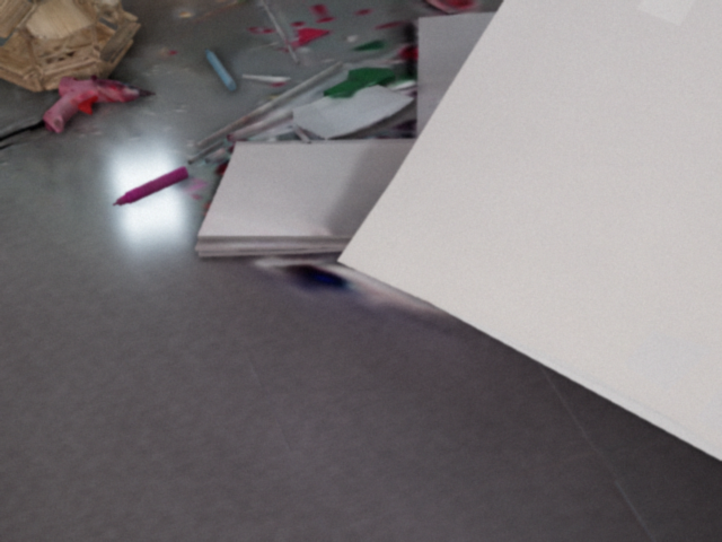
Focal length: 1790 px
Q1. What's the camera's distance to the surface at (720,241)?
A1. approx. 1.89 m

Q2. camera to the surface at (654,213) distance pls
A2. approx. 1.94 m

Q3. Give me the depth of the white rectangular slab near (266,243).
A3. approx. 2.13 m

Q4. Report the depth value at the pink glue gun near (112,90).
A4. approx. 2.41 m

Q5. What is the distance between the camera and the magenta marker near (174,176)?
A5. approx. 2.25 m

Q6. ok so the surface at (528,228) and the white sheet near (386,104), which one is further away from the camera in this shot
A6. the white sheet near (386,104)

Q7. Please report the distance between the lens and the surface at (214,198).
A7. approx. 2.20 m

